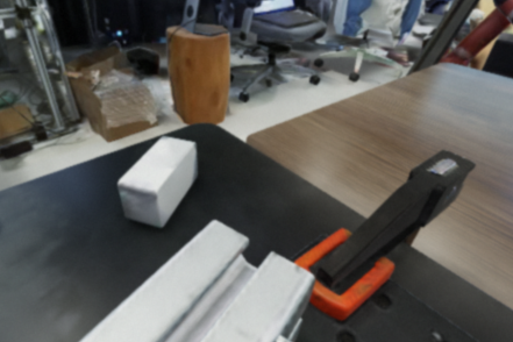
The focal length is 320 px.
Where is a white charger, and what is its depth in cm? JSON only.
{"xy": [149, 193], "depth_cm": 16.2}
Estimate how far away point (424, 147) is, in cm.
31.9
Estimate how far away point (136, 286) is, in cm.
14.9
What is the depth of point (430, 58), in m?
0.538
